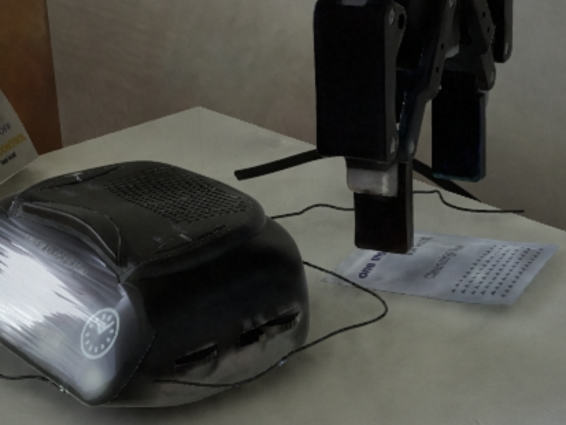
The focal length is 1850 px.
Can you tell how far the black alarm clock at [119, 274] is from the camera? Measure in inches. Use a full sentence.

The z-distance from the camera to the black alarm clock at [119, 274] is 25.5 in.

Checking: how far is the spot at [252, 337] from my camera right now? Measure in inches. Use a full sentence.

The camera's distance to the spot at [252, 337] comes out to 25.7 in.

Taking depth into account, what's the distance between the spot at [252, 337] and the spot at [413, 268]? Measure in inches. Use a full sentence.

distance from the spot at [252, 337] to the spot at [413, 268] is roughly 4.5 in

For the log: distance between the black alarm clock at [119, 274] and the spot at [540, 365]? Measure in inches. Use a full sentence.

The distance from the black alarm clock at [119, 274] to the spot at [540, 365] is 6.1 in.

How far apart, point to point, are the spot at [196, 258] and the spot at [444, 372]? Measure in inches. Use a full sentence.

Measured point to point, the spot at [196, 258] and the spot at [444, 372] are 3.9 in apart.

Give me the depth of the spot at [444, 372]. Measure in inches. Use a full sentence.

Looking through the camera, the spot at [444, 372] is about 26.3 in away.

